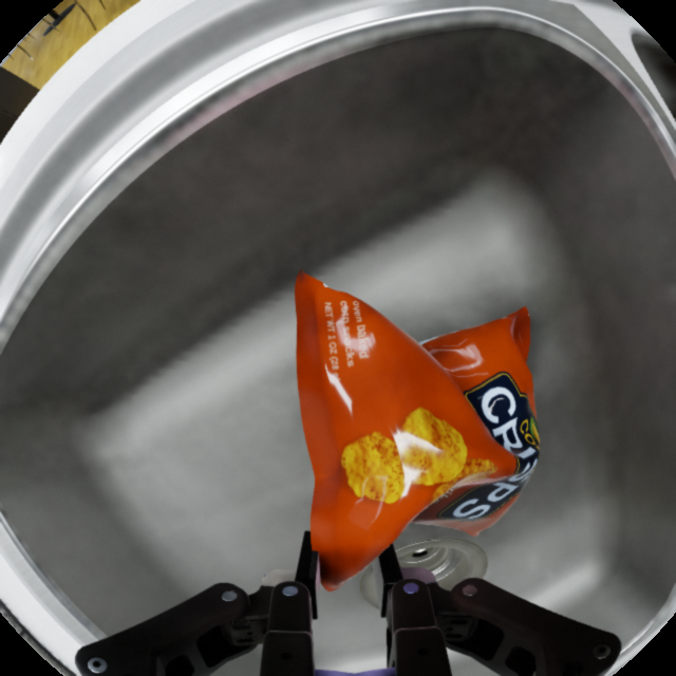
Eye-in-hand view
Query: Compute the norm of the vector from the surface at (45,294) to the surface at (61,383). Measure in millimetres.
Result: 102
Query: distance from camera to the surface at (61,383), in millimetres?
Result: 124
Query: For this image, determine the depth of the surface at (671,316). Measure in millimetres.
Result: 69
Query: Is the separation between the surface at (530,521) and the camera under 300 mm?
Result: Yes.
Query: the depth at the surface at (107,283), in millimetres?
Result: 84
Query: What distance is the surface at (264,290) from the camera at, in millimetres?
Result: 159
